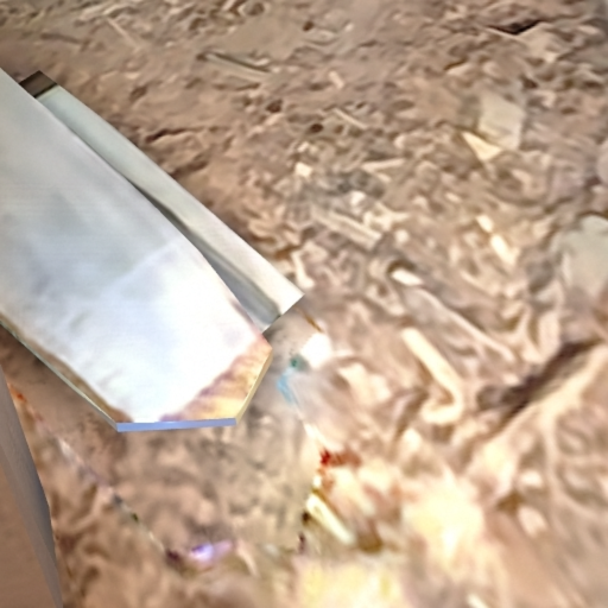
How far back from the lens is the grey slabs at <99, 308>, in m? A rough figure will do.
1.7
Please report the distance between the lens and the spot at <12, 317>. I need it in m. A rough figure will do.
1.7
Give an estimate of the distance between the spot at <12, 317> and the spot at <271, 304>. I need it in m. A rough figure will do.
0.2
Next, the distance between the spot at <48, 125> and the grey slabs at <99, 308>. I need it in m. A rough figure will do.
0.2
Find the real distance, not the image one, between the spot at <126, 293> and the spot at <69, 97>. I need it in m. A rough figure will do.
0.2
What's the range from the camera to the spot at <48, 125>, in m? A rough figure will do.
1.8
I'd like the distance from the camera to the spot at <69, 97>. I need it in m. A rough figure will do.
1.9
